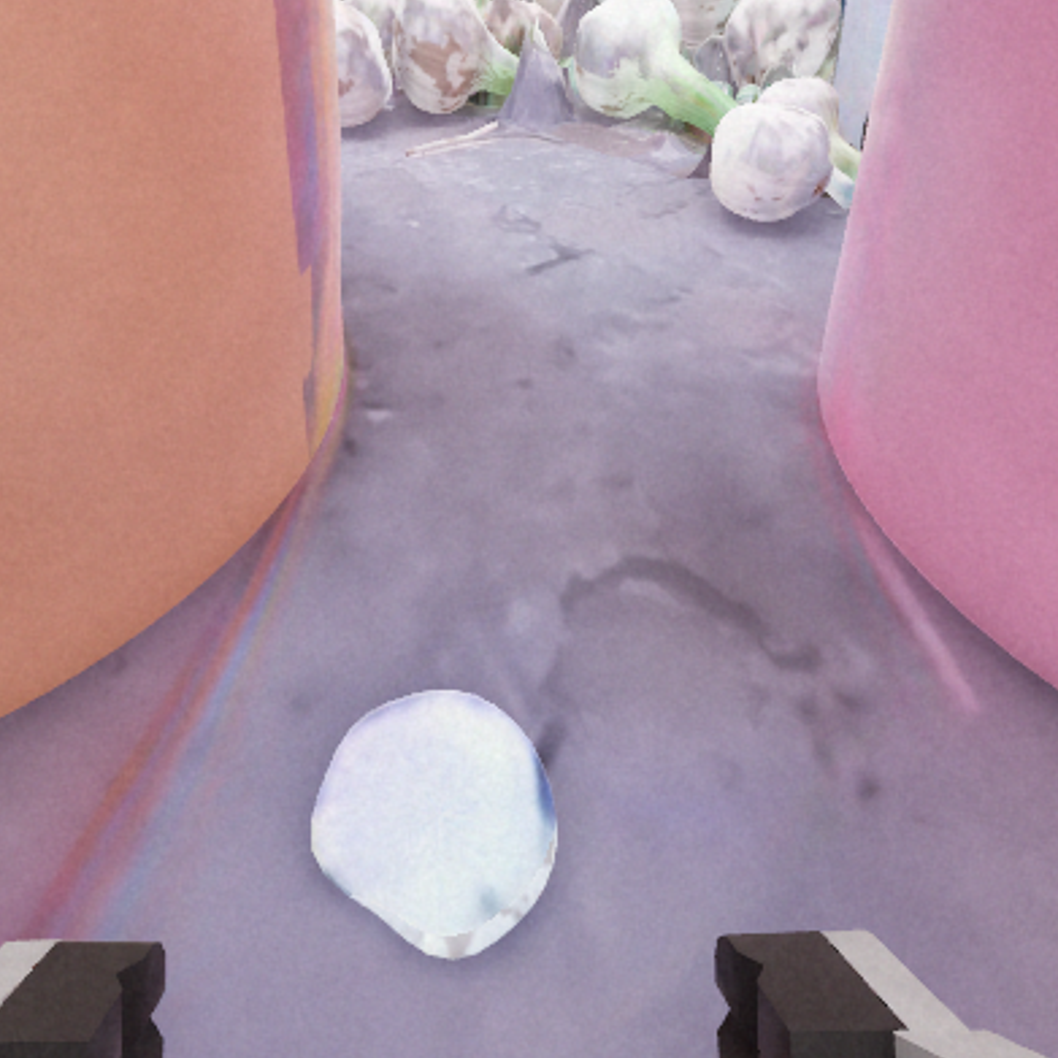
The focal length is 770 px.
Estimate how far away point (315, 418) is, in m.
0.199
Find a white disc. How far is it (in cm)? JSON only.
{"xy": [442, 842], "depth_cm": 12.5}
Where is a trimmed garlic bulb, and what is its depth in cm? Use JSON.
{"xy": [777, 171], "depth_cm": 29.6}
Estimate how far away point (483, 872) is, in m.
0.123
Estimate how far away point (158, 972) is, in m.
0.075
